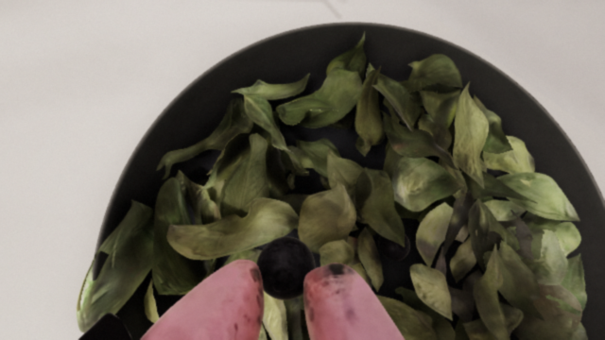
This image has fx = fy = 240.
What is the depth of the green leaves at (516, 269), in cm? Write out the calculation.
Real size ≈ 8.2 cm
Endpoints: (508, 173), (522, 331)
Size in the image = √((522 - 508)² + (331 - 173)²) = 159 px
Depth = focal length × real size / size in the image = 240 × 8.2 / 159 = 12.4 cm
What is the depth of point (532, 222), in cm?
13.1
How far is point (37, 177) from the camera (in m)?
0.12
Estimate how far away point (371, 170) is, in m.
0.12
